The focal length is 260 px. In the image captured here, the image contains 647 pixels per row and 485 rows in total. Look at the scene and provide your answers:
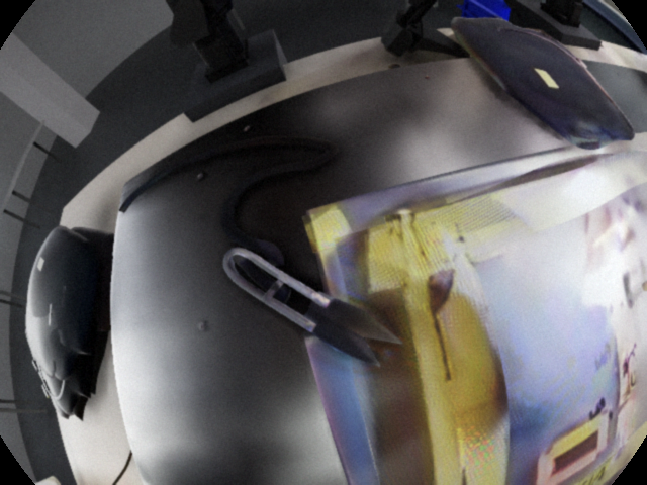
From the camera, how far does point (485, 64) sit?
174mm

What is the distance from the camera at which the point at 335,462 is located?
0.123 m

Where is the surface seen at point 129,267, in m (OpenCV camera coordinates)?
(-0.198, 0.025, 0.214)

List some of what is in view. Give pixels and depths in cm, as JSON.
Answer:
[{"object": "thread snips", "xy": [325, 316], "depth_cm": 14.7}, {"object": "dark fabric panel", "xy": [541, 70], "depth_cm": 15.5}]

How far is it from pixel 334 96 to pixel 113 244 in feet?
0.956

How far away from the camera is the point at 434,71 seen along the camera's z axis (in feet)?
0.650

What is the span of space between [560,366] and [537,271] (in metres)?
0.067

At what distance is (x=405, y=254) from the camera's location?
0.499 feet

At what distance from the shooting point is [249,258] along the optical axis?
0.169 metres

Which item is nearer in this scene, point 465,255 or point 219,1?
point 465,255

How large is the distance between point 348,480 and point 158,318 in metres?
0.193

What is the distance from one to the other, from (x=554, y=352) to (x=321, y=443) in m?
0.159

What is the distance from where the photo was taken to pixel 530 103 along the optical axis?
14.8 cm

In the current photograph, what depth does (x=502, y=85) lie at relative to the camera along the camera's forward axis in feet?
0.532

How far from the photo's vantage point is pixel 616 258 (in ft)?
0.348

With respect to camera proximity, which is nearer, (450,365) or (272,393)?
(450,365)

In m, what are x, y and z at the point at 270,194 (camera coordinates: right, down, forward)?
(-0.041, -0.037, 0.193)

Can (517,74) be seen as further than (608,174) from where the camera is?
Yes
